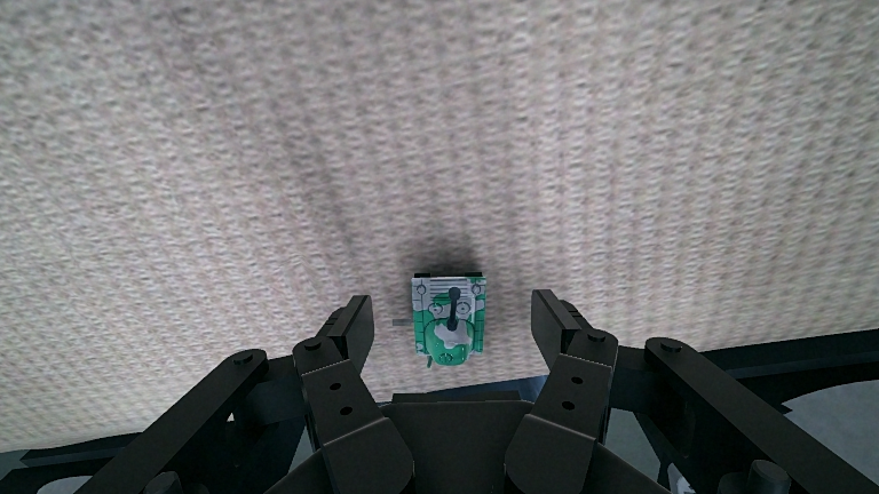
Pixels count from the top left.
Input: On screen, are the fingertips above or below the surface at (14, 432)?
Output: above
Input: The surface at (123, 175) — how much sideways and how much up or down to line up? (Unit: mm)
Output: left by 145 mm; up by 58 mm
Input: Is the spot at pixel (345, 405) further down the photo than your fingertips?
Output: yes
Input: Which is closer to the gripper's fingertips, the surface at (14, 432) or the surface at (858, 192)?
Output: the surface at (858, 192)
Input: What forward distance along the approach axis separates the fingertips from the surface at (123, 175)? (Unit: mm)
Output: about 13 mm
